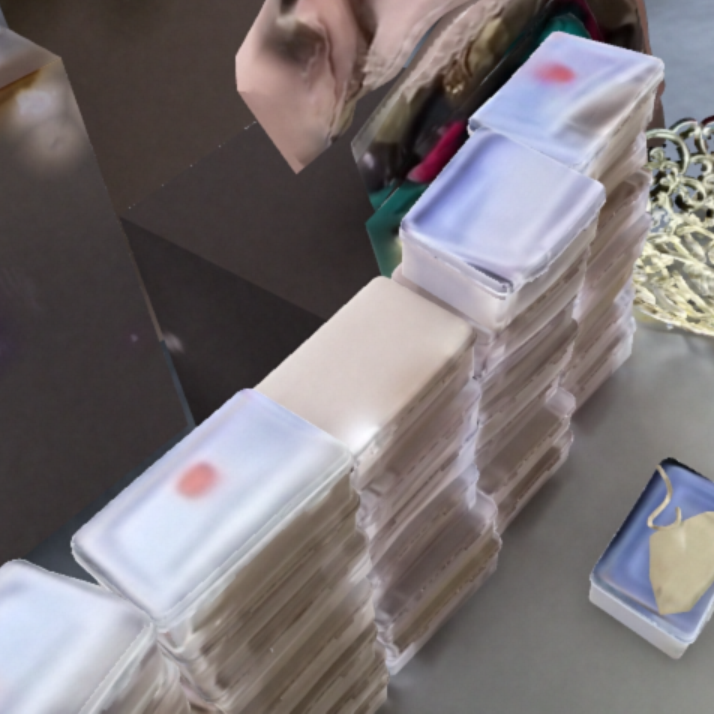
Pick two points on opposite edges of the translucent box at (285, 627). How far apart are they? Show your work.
Actual size ≈ 10.1 cm
Edge pixels: (201, 697), (370, 559)
Size in the image = √((370 - 201)² + (697 - 559)²) = 218 px
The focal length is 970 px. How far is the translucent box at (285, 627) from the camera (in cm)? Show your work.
Depth = focal length · actual size / size in the image = 970 · 10.1 / 218 = 44.9 cm
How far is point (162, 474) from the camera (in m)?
0.388
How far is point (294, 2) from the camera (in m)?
1.031
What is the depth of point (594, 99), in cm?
54.4
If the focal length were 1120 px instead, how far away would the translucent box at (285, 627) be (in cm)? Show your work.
Depth = focal length · actual size / size in the image = 1120 · 10.1 / 218 = 51.9 cm
